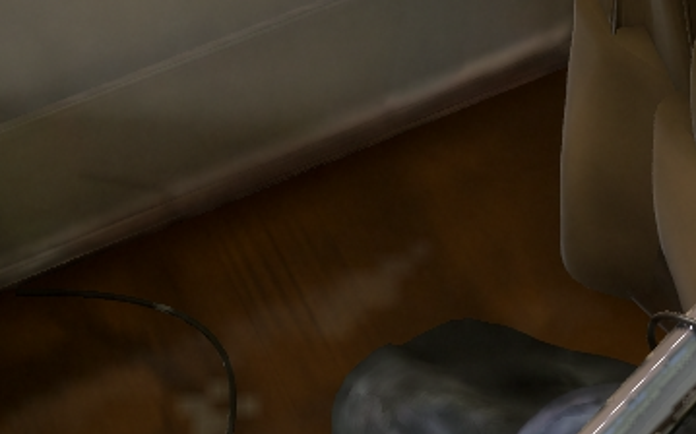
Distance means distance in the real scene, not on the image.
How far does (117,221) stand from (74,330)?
130 millimetres

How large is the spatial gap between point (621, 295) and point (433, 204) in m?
0.240

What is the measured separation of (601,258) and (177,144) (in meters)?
0.457

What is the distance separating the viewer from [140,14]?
1725 millimetres

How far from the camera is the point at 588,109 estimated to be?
155.2cm

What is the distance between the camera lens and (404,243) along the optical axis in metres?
1.812

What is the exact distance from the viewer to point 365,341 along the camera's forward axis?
1.732 meters

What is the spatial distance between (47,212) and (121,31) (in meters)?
0.213

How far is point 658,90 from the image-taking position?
56.84 inches

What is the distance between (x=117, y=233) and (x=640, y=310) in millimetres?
548

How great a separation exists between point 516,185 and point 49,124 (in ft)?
1.576

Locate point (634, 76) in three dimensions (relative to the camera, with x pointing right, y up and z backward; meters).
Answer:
(0.236, 0.116, -1.461)

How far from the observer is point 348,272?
5.898 ft

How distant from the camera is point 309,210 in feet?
6.121

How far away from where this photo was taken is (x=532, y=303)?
173.0cm

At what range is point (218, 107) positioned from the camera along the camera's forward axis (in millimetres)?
1815

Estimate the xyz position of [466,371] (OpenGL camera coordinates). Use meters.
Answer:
(0.054, -0.070, -0.808)

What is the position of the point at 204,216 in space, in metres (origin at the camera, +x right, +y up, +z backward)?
(-0.152, 0.001, -1.882)
